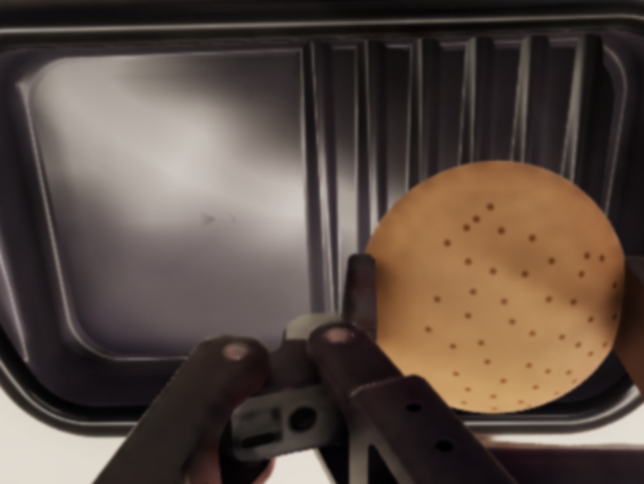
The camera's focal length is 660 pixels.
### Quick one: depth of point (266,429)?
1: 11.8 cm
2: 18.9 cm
1

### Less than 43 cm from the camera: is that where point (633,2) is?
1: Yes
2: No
1

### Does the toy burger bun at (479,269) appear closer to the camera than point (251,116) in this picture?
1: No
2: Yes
2

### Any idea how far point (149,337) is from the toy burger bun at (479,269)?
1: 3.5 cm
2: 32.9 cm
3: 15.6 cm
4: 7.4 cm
3

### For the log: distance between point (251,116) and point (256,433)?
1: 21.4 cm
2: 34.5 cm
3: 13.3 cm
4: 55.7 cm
3

